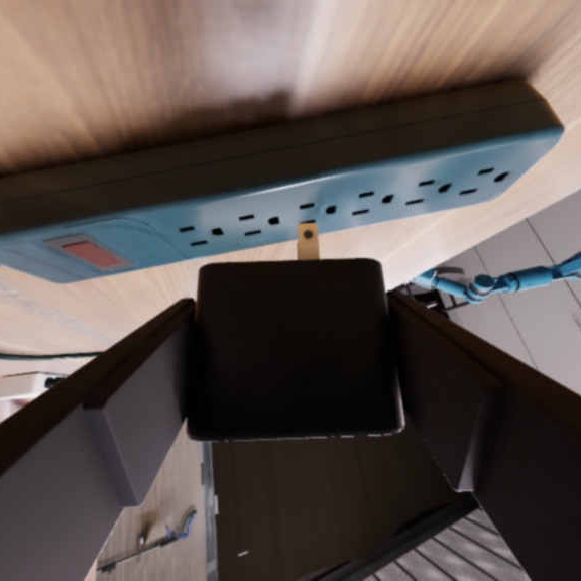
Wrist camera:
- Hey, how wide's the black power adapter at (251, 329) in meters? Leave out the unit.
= 0.049
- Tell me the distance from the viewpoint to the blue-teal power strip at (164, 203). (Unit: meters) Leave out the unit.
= 0.092
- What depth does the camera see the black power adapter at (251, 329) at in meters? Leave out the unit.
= 0.056
